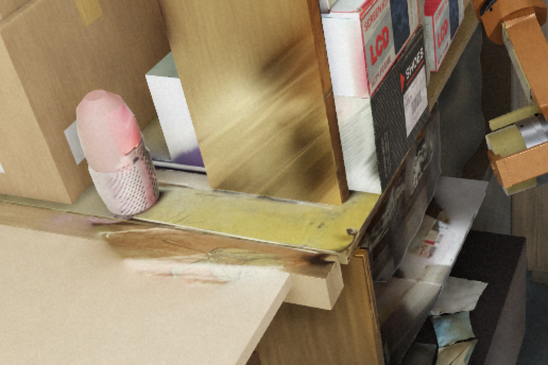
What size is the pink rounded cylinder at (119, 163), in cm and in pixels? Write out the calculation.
Actual size ~ 15.2 cm
Edges: (95, 90), (136, 213)
Size in pixels = sqrt((136 - 95)**2 + (213 - 90)**2) = 130 px
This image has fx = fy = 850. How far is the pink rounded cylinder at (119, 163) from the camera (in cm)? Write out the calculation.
Depth = focal length * actual size / size in pixels = 850 * 15.2 / 130 = 99.4 cm
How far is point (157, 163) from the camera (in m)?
1.094
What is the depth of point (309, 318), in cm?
102.9
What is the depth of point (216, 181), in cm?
102.5
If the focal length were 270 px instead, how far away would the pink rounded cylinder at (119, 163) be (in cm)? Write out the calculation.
Depth = focal length * actual size / size in pixels = 270 * 15.2 / 130 = 31.6 cm
